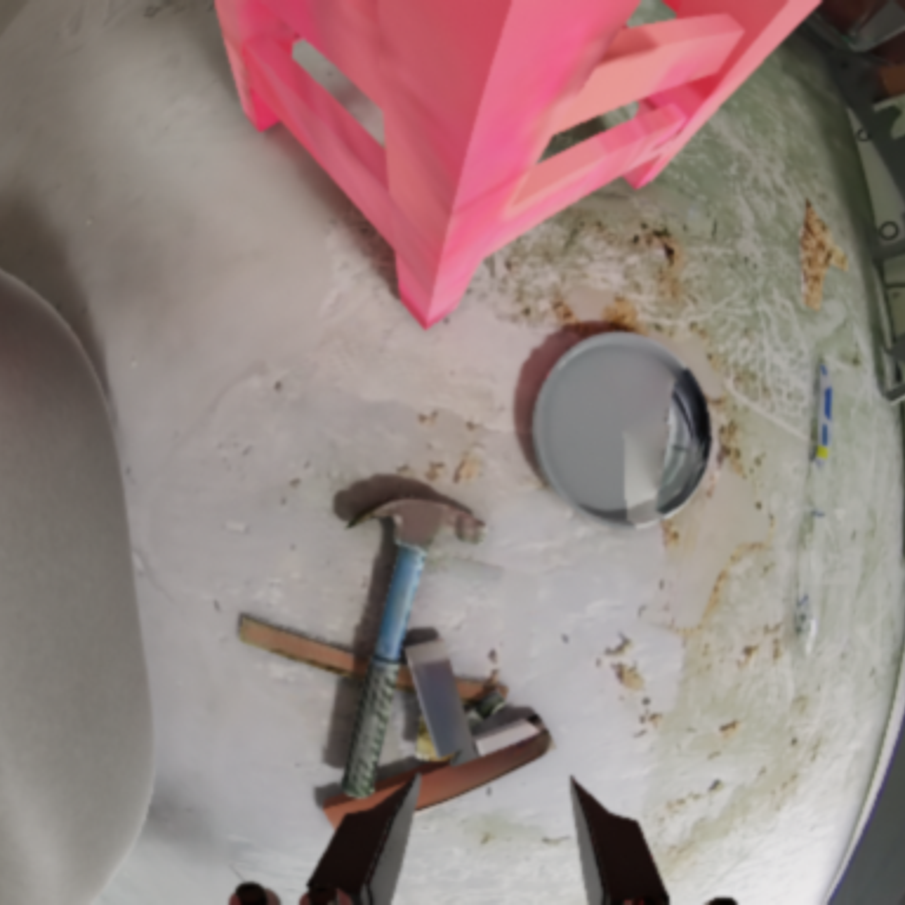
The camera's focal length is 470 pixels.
How wide does the round grey tray at pixel 656,415 measure?
[A] 539 mm
[B] 254 mm
[C] 370 mm
[D] 175 mm
Answer: [D] 175 mm
How much is the distance from the round grey tray at pixel 656,415 to the pink stool at pixel 441,185?
[A] 304 mm
[B] 437 mm
[C] 211 mm
[D] 146 mm
Answer: [A] 304 mm
Estimate how far from the lens the round grey tray at pixel 656,415 is.
[A] 690 mm
[B] 431 mm
Answer: [B] 431 mm
